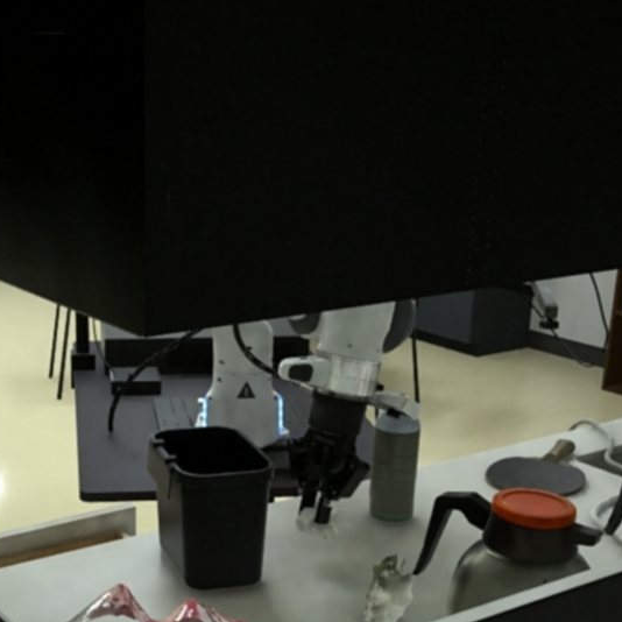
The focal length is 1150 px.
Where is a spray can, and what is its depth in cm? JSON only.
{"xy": [396, 475], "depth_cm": 166.5}
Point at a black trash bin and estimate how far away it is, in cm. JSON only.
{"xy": [209, 545], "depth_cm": 145.2}
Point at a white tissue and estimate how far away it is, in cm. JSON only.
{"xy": [384, 602], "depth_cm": 136.2}
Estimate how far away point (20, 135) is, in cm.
91.5
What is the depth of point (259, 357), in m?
2.120
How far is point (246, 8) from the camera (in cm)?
76.8
